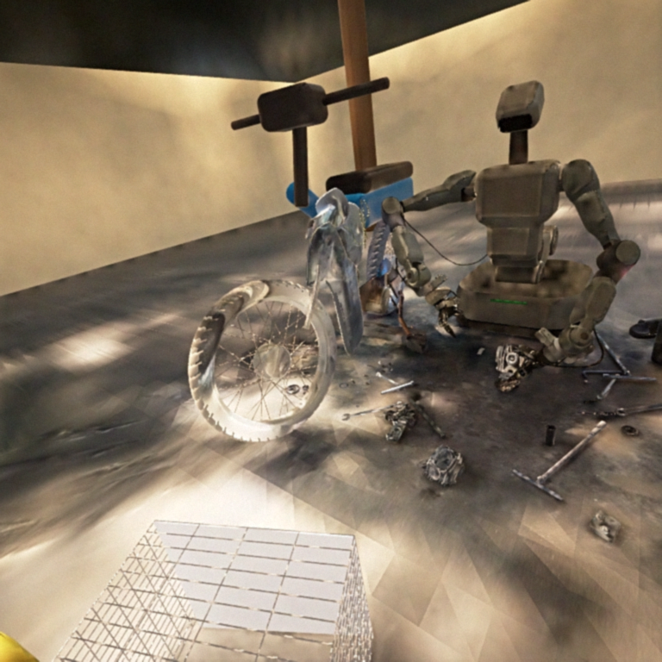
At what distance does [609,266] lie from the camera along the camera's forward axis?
1.272 metres

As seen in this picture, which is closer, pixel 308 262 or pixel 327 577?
pixel 327 577

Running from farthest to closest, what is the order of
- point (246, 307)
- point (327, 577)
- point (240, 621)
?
point (246, 307)
point (240, 621)
point (327, 577)

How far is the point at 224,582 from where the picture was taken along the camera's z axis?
0.780 m

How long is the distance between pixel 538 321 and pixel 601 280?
0.441m

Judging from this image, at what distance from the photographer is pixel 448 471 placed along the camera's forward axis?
1.099 metres

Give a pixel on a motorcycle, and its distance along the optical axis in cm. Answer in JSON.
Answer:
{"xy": [325, 243], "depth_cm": 122.7}

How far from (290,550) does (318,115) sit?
1.168 m

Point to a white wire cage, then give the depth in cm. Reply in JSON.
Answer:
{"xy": [293, 575], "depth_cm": 72.9}

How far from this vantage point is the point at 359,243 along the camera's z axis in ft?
4.710

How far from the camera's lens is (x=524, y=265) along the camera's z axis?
1668 mm

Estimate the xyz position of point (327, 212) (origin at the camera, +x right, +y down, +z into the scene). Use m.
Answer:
(-0.013, -0.394, 1.233)

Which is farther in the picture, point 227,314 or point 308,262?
point 308,262

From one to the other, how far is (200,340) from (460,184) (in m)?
1.268

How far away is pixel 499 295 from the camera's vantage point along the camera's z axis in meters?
1.750

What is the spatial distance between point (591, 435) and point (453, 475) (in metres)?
0.486

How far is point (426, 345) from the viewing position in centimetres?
186.1

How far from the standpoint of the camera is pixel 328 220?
1244 mm

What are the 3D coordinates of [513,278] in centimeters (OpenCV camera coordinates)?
(87.5, -25.0, 178.1)
